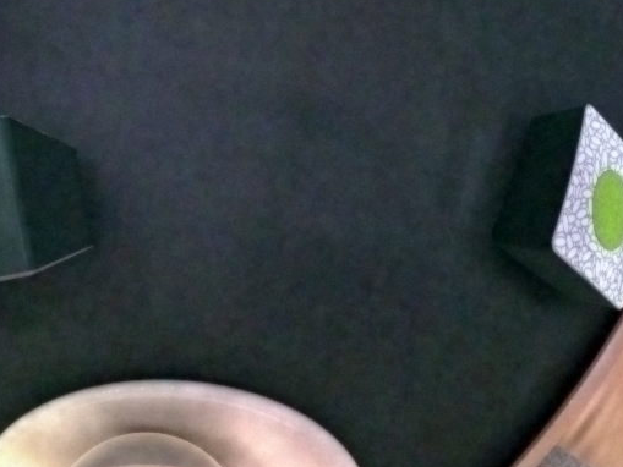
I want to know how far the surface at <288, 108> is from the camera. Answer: ~0.089 m.
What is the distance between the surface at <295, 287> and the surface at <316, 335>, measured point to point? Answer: ~0.012 m.
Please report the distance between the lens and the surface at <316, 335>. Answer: ~0.094 m.
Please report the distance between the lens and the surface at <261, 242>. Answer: ~0.089 m.
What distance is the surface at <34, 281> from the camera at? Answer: ~0.077 m.
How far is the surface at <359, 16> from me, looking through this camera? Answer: ~0.092 m.
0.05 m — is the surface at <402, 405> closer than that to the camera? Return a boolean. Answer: False
